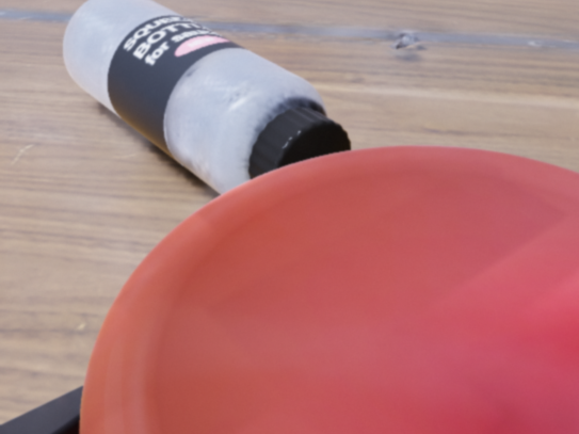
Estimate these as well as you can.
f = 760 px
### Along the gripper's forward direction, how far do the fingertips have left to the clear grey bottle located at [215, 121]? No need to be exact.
Roughly 8 inches ahead of the tips.

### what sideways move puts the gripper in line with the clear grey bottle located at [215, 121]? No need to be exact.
Should be 2 inches to the left.

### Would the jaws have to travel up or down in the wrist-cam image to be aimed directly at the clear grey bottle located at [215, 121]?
Move the hand up.

